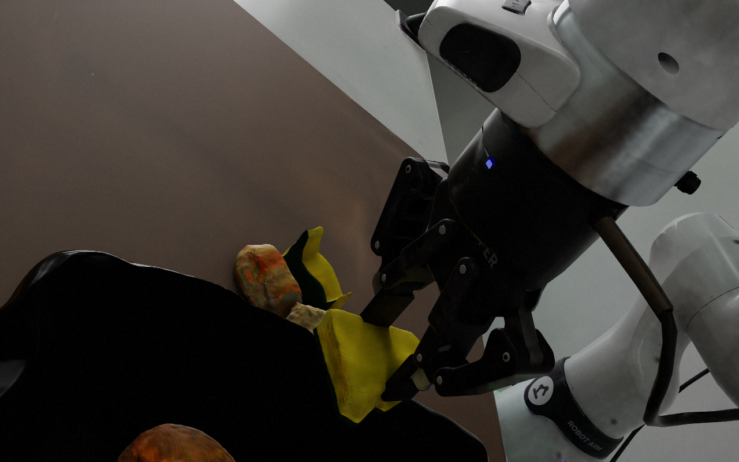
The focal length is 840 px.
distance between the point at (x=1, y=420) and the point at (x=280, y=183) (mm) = 513
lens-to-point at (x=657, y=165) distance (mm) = 335
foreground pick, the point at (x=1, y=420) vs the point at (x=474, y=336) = point at (x=1, y=420)
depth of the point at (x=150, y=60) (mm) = 814
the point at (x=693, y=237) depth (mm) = 943
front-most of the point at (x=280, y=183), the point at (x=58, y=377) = point at (x=58, y=377)
